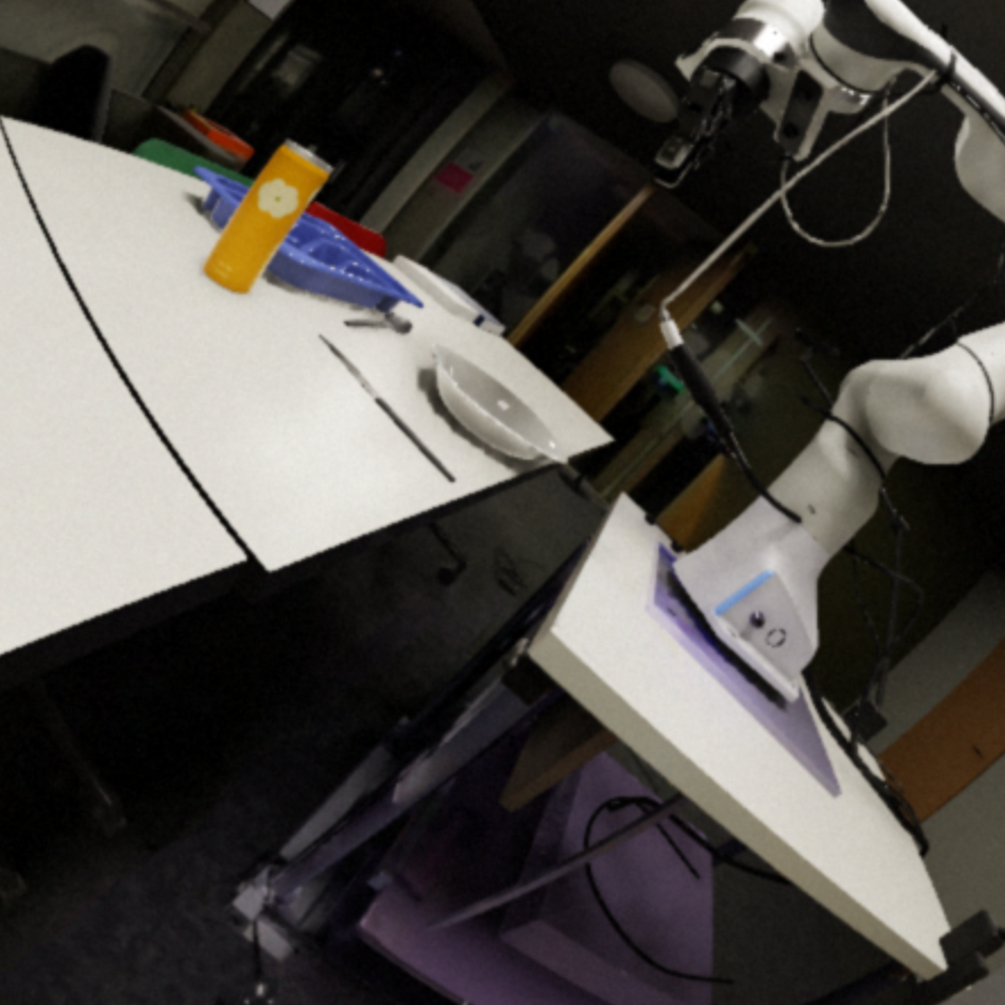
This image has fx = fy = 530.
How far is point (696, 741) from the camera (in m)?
0.348
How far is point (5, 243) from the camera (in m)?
0.195
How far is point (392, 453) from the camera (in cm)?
41.1
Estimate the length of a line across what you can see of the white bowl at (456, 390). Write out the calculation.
True size ≈ 17.1 cm
Opposite edges: (436, 368), (553, 461)
Apparent size = √((553 − 436)² + (461 − 368)²) = 149 px
